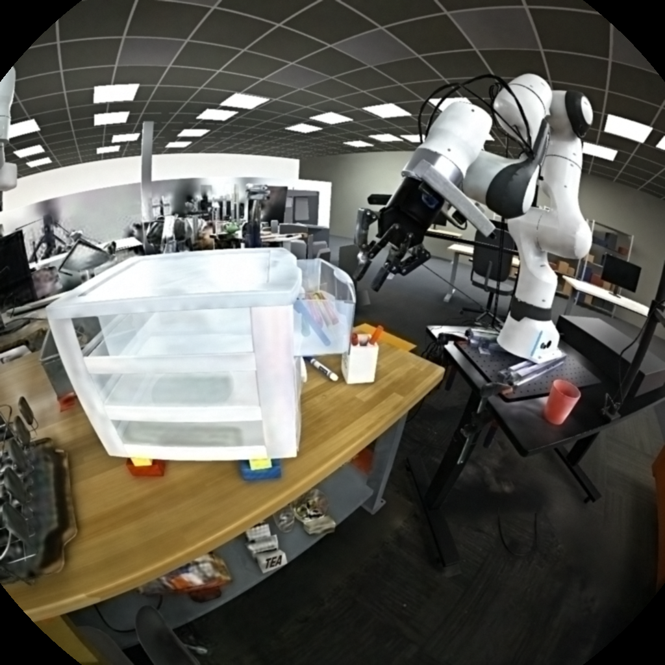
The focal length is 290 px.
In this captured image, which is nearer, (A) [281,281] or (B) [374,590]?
(A) [281,281]

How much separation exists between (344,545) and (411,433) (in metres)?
0.77

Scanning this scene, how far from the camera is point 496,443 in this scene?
140.8 cm

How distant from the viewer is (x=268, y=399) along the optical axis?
33.9 centimetres

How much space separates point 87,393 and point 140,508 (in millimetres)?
194

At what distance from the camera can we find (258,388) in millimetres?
328

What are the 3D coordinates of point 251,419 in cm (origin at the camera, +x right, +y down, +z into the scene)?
(-10.4, 11.1, 34.8)

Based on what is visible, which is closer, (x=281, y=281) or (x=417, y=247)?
(x=281, y=281)

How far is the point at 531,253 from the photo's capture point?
58.6cm

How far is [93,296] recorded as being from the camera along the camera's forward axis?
253mm

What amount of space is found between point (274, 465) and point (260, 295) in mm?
269

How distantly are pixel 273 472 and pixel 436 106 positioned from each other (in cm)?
60.0

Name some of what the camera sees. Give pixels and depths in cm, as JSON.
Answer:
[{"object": "red block", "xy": [155, 467], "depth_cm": 36.4}, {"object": "dish rack", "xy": [51, 495], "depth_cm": 25.7}, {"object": "red cup", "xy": [556, 412], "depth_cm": 48.0}]

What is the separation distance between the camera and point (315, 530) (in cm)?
80.5

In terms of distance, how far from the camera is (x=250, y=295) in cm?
27.7

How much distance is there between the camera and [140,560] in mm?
238

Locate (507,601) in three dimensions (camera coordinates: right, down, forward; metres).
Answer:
(0.671, 1.030, 0.600)

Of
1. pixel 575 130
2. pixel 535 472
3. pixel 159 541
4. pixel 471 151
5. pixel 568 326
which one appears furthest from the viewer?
pixel 535 472
